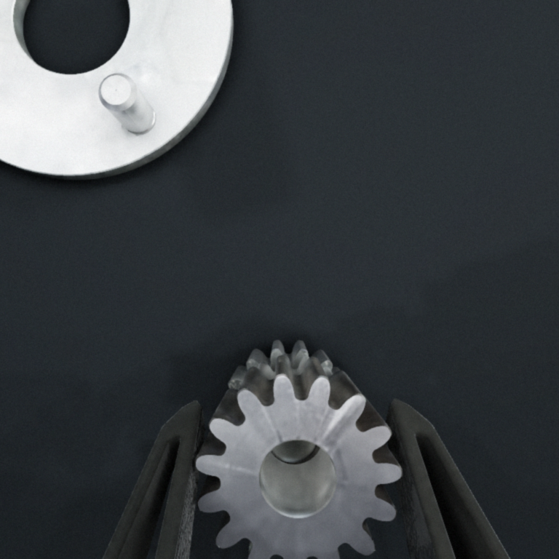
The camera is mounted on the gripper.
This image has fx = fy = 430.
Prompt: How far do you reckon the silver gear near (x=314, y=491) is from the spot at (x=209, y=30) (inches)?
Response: 7.1

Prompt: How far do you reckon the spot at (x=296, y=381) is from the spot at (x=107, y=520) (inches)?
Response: 5.4

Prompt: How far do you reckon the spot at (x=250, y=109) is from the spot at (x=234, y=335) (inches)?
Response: 3.9

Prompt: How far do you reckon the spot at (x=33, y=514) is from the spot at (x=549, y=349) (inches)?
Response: 9.2

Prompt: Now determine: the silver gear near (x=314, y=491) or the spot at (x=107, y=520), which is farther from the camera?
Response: spot at (x=107, y=520)

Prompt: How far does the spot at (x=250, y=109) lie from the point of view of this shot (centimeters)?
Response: 19.0

